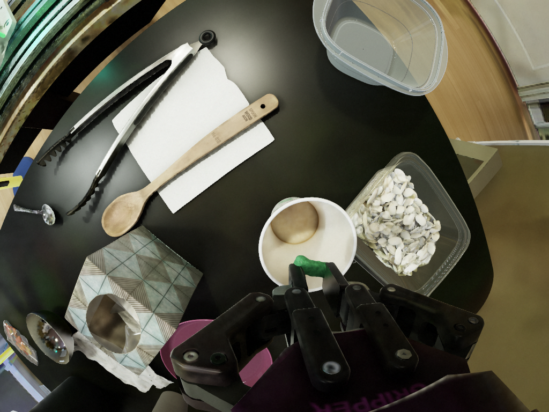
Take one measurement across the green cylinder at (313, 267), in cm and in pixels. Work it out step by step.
Actual size ≈ 2.3 cm
Opposite edges: (293, 262), (325, 271)
Size in the image = √((325 - 293)² + (271 - 262)²) = 33 px
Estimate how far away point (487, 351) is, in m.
0.302
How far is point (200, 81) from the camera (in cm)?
28.3
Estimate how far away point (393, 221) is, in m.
0.310
